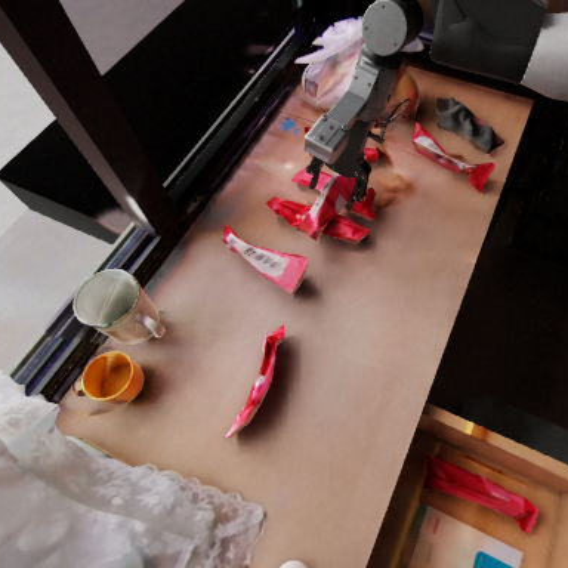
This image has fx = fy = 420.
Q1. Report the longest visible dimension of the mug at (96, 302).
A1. Roughly 0.117 m at its longest.

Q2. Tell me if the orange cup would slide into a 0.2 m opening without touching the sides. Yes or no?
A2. Yes.

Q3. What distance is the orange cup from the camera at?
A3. Roughly 0.621 m.

